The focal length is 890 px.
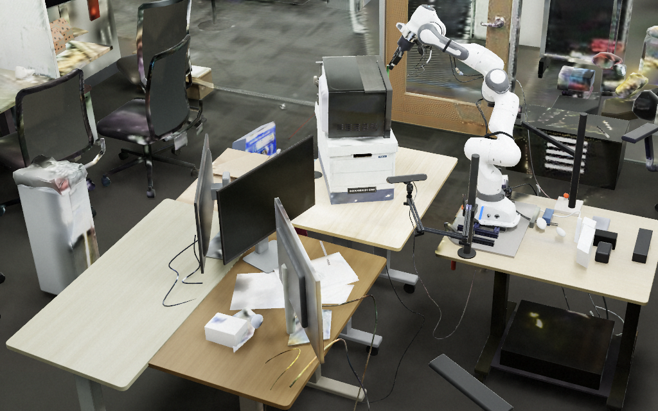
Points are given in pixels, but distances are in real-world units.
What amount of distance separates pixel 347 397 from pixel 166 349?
1.135 m

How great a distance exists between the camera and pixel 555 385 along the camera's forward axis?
4.327 m

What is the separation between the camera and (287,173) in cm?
386.2

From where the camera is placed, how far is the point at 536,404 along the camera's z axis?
4221 millimetres

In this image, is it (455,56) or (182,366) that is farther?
(455,56)

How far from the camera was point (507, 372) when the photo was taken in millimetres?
4416

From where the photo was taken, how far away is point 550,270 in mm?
3853

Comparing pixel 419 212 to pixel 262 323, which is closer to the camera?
pixel 262 323

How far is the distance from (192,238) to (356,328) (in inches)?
43.81

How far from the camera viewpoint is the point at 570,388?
4149 millimetres

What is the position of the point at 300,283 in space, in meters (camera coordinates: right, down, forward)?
(-0.103, 0.280, 3.181)

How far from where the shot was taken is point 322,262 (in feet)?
12.987

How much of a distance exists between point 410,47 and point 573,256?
1.249m

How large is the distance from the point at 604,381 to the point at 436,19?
1.878 meters

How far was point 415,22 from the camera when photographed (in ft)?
13.713

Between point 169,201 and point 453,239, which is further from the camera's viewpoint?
point 169,201

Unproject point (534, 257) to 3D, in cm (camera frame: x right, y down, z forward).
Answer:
(91.6, 23.3, 393.9)

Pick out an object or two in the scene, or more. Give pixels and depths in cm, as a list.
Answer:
- black monitor (245, 209): 371.2 cm
- black microwave oven (355, 106): 408.8 cm
- cardboard box (369, 144): 413.2 cm
- flat white paper (328, 273): 388.0 cm
